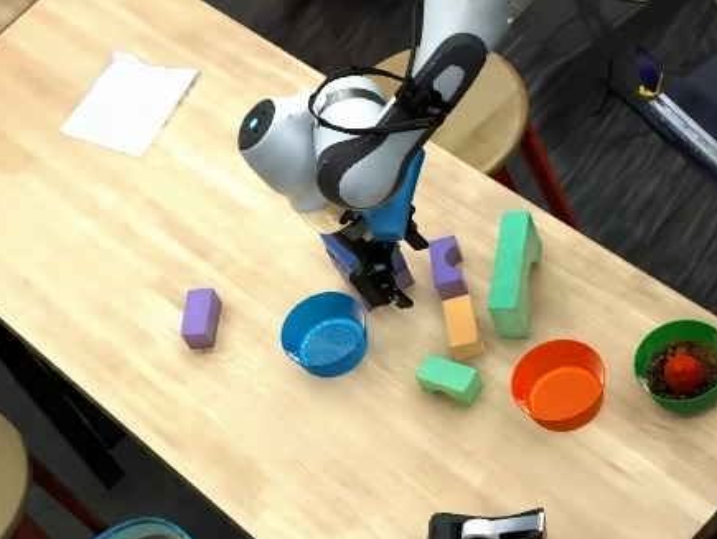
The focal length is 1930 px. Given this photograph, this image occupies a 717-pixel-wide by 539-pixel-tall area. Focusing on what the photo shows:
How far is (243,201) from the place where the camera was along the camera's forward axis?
2802 millimetres

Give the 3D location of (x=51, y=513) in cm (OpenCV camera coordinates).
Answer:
(-61.4, 48.9, 383.9)

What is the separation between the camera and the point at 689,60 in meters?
4.02

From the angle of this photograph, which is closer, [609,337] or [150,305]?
[609,337]

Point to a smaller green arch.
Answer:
(444, 370)

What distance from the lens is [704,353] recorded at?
239.9 centimetres

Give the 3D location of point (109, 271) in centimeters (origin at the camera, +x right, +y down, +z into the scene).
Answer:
(-36.3, 0.2, 280.2)

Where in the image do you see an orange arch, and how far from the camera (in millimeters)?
(472, 343), 2495 millimeters

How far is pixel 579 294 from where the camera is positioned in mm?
2532

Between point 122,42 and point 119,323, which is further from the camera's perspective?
point 122,42

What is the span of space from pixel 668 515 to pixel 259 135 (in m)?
0.67

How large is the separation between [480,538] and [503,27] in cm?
60.7

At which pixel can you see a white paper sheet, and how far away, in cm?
(144, 93), 299.0 cm

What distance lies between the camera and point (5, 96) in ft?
10.12

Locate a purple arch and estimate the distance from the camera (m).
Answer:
[442,267], 2.574 m

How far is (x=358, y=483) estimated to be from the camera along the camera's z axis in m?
2.46

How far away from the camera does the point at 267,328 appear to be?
2.65 m

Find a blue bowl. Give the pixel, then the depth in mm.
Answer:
(305, 340), 2615 mm

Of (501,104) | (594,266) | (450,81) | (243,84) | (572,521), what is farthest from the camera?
(501,104)

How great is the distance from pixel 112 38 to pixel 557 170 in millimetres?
1189

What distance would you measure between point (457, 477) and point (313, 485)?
0.627ft

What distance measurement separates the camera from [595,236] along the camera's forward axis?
382.4 cm
